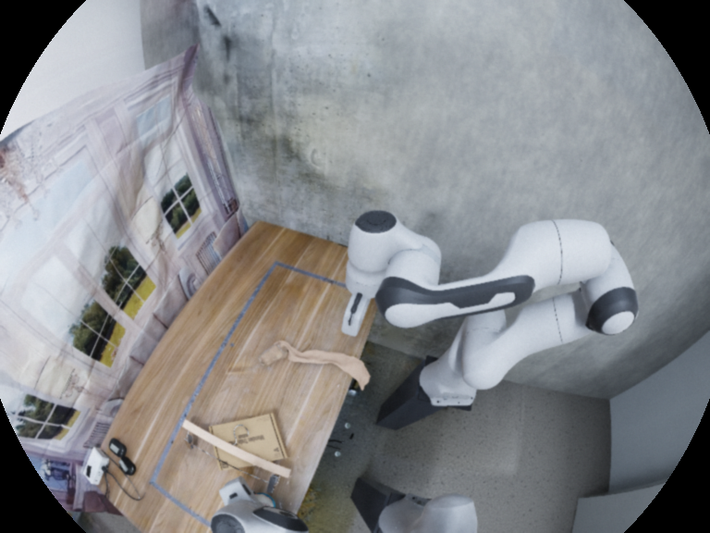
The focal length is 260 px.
Please report the distance between the lens and the brown cardboard package located at <267, 448>. -> 58.4 cm from the camera.
Please report the distance between the lens and pixel <183, 502>. -> 44.0 cm from the camera.
Please report the distance between the lens and the beige wrap located at <322, 357>. -> 85.8 cm from the camera.
